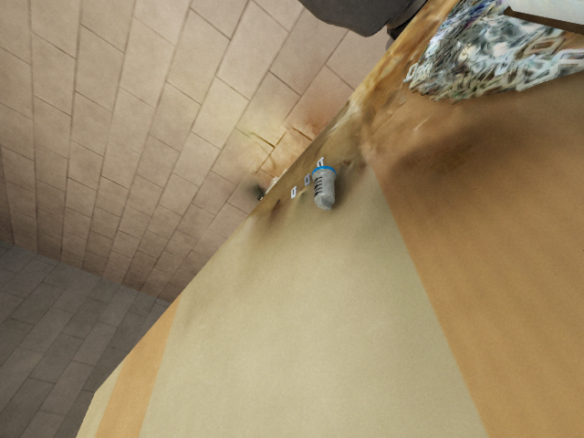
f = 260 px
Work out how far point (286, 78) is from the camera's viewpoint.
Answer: 54.8 inches
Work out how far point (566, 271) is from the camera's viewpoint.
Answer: 2.7 inches
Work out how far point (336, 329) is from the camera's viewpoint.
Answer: 4.9 inches
